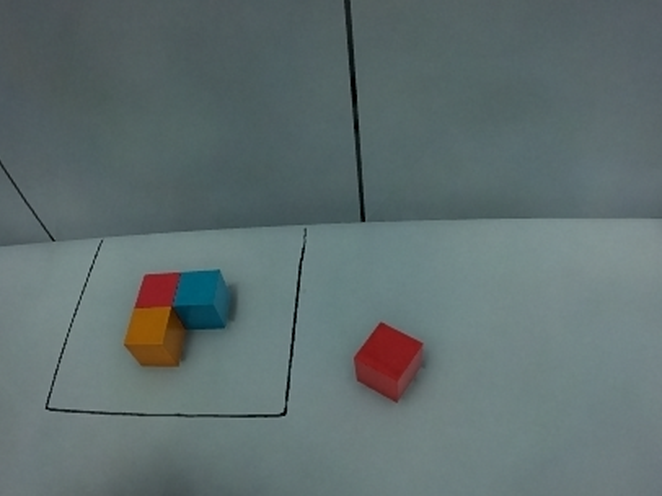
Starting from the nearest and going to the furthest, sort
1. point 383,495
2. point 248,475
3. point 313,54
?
point 383,495
point 248,475
point 313,54

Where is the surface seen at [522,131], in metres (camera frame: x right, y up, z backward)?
(0.175, 0.110, -0.412)

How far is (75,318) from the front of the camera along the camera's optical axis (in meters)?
0.470

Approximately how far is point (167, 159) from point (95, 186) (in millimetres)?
103

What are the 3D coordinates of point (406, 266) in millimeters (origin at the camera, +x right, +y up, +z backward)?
(75, -18, -471)

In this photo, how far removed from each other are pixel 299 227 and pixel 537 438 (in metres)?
0.323

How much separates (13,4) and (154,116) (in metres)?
0.174

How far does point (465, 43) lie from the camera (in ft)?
1.149

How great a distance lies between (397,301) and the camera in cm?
44.4

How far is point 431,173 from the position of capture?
1.511 ft

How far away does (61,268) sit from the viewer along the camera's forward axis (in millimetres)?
526

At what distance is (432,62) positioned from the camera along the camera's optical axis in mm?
367

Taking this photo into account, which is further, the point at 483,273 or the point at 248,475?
the point at 483,273

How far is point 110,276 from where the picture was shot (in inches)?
19.94

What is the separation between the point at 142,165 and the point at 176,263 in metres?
0.113

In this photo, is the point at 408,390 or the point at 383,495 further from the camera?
the point at 408,390

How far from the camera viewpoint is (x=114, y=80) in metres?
0.386
